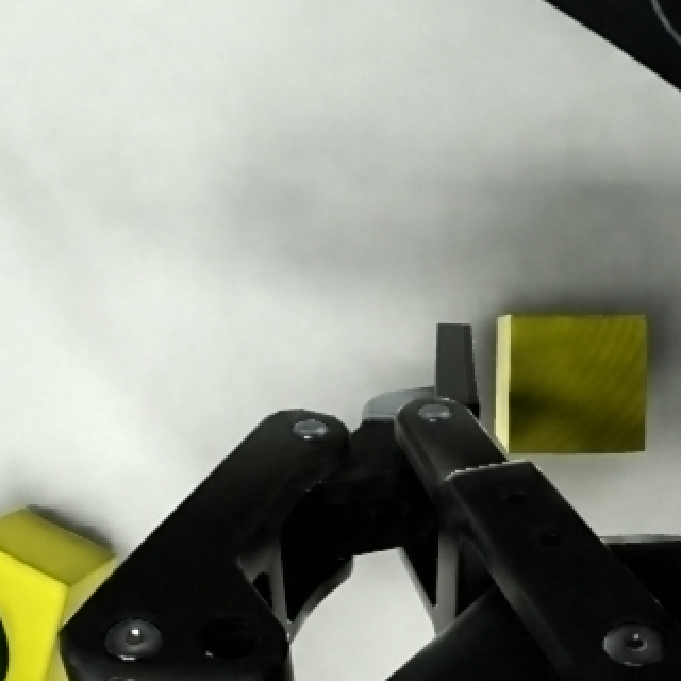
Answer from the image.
1. How far does the camera sit from the small yellow cube at pixel [601, 386], in cm? Leave out the unit.
15.8
2. How far is the spot at pixel [399, 358] beyond the spot at pixel [588, 369] as seen from the camera, in cm? Leave out the unit.
3.5
3. What's the camera depth reading for the spot at pixel [30, 411], in cm? Leave out the unit.
20.4
4. Which sits in front relative to the camera, the spot at pixel [437, 624] or the spot at pixel [139, 277]?
spot at pixel [437, 624]
5. Compared with the spot at pixel [605, 209], is the spot at pixel [556, 424] farther from the camera? Answer yes or no.
no
6. How far does the small yellow cube at pixel [601, 386] sit from the spot at pixel [556, 424], in cm? Leave out the unit.
1.2
